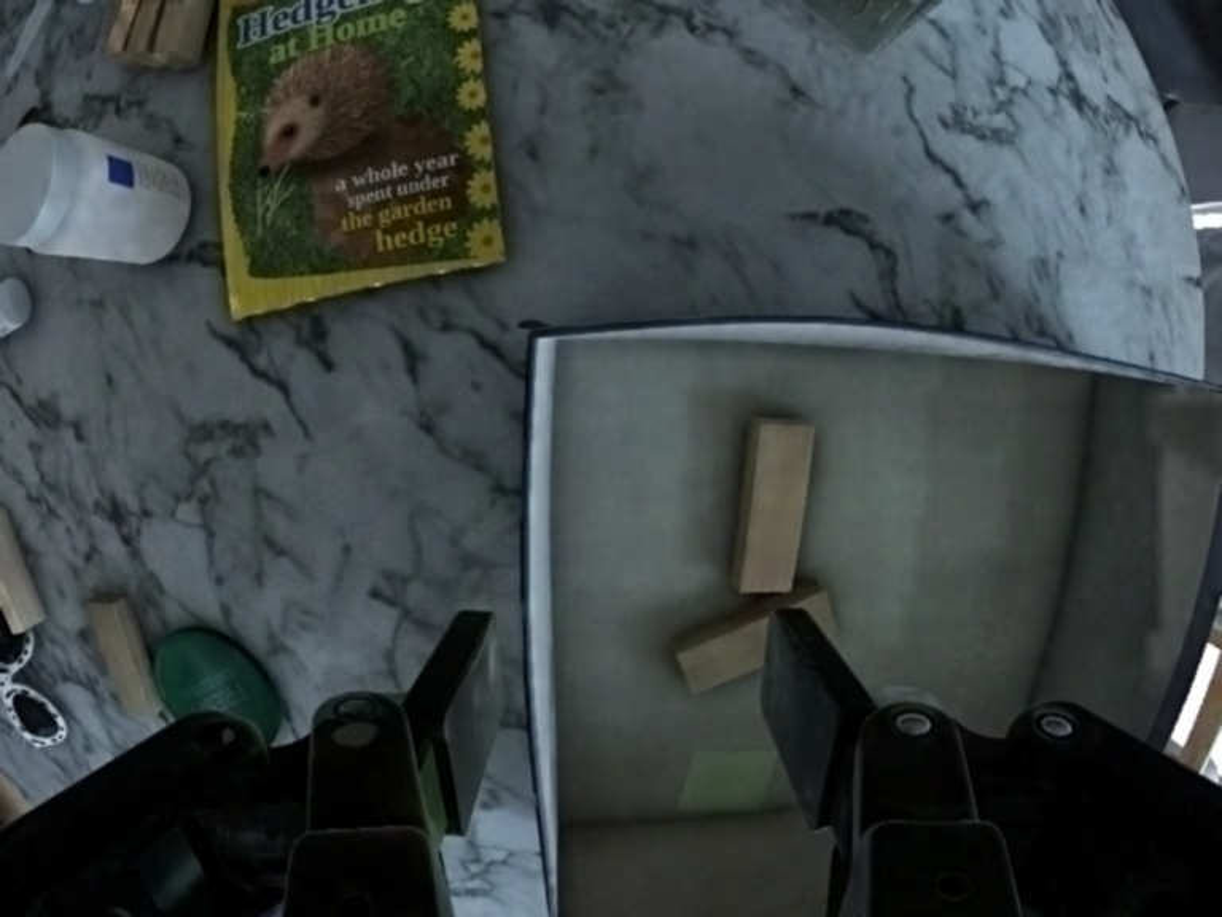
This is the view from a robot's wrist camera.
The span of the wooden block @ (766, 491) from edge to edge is 1.1 inches.
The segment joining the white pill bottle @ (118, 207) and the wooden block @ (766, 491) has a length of 11.7 inches.
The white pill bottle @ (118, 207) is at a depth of 6.8 inches.
